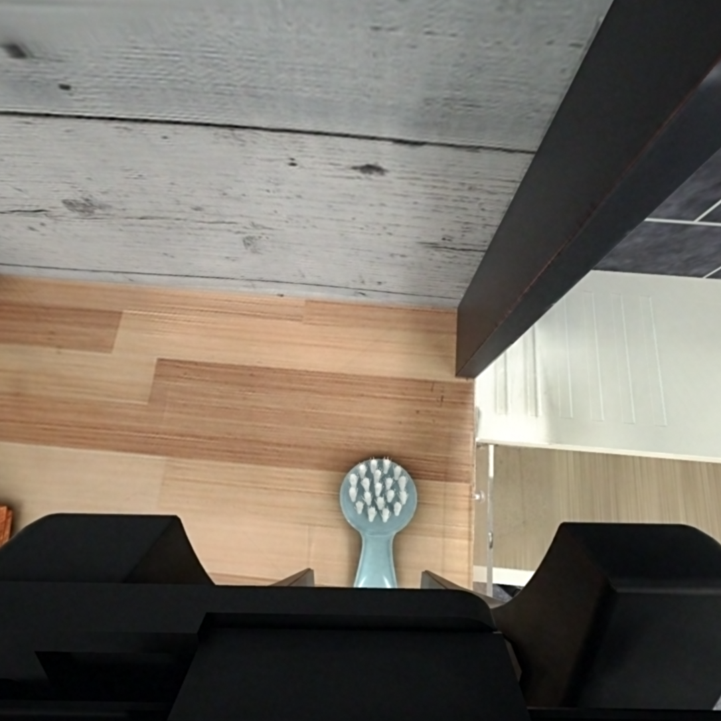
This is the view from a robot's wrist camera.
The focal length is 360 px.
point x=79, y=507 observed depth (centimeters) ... 20.6
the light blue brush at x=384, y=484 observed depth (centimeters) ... 19.2
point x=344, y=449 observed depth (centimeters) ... 21.2
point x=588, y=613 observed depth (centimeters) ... 4.0
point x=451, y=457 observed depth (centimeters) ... 20.8
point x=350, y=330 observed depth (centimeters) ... 23.6
